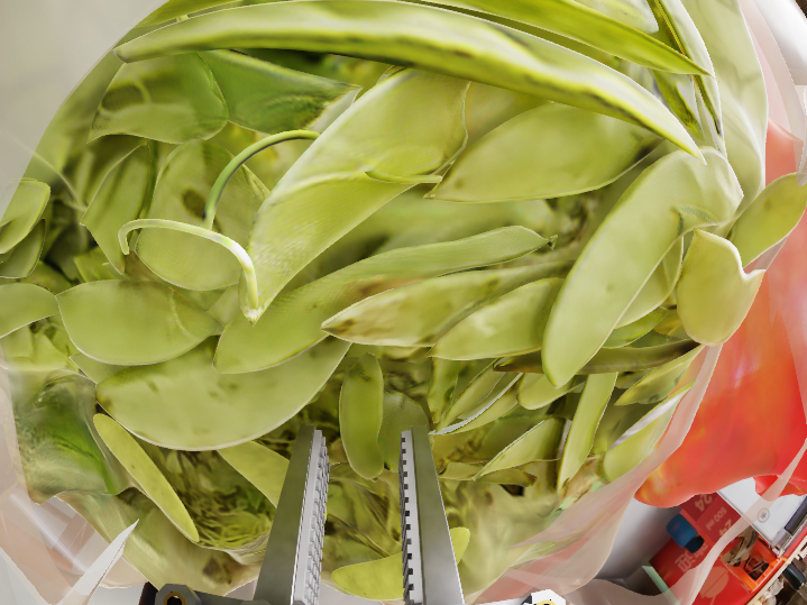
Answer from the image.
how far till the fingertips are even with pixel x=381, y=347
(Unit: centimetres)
1.7 cm

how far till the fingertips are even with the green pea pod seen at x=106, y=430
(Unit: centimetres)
2.2 cm

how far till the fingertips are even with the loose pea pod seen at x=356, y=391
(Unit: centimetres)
0.6 cm

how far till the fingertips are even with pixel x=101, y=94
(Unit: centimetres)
0.7 cm

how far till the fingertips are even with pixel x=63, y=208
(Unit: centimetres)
2.0 cm

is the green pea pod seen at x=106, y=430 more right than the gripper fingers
no

